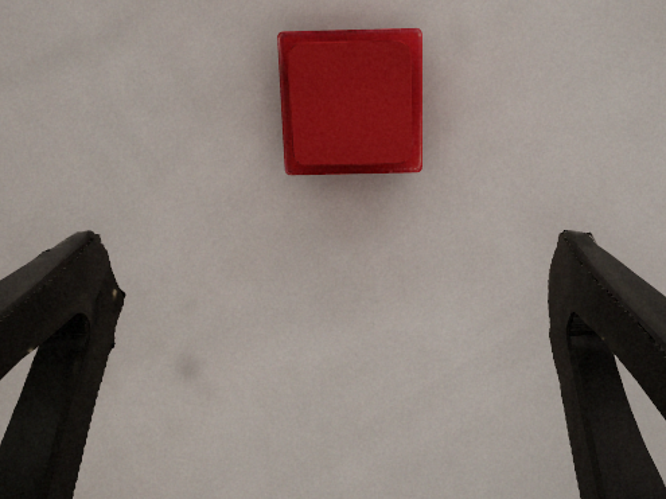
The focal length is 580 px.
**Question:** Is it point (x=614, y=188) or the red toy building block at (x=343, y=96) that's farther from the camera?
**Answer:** For point (x=614, y=188) versus the red toy building block at (x=343, y=96), the deeper object is point (x=614, y=188).

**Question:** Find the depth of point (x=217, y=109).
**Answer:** From where the picture was taken, point (x=217, y=109) is about 16.6 cm away.

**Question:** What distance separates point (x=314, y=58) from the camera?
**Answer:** The picture puts point (x=314, y=58) at a depth of 12.1 cm.

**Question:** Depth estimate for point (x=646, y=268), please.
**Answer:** By my estimate, point (x=646, y=268) is 17.1 cm from the camera.

